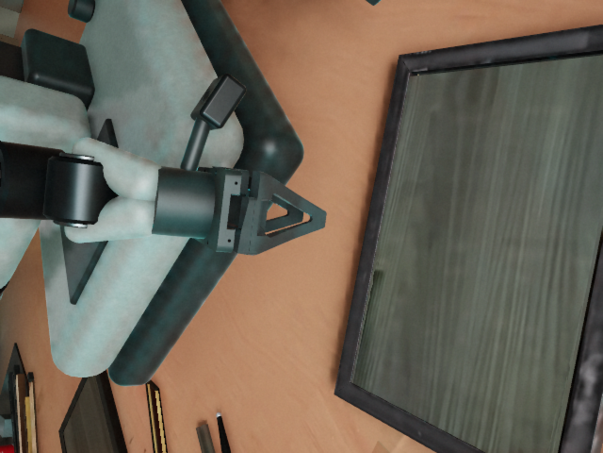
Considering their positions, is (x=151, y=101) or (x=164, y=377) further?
(x=164, y=377)

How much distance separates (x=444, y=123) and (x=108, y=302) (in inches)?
17.91

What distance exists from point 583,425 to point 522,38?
305 millimetres

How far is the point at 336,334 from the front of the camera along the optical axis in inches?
24.19

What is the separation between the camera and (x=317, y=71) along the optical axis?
0.706 m

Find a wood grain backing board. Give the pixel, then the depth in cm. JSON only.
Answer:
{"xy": [449, 239], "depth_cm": 49.5}

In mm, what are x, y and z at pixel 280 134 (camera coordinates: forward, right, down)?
(607, -23, -100)

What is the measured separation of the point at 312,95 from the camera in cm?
70.8

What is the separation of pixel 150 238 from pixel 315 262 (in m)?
0.192

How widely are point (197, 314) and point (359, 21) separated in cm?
48.7

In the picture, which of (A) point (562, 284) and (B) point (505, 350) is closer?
(A) point (562, 284)

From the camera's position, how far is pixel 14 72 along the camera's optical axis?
0.760m

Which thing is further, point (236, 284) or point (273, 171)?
point (236, 284)

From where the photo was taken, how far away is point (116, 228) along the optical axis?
44.4cm

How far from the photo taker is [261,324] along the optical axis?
72.7 cm

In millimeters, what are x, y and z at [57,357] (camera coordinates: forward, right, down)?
(771, -338, 180)

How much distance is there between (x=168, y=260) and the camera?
674 millimetres

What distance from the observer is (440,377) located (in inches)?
19.03
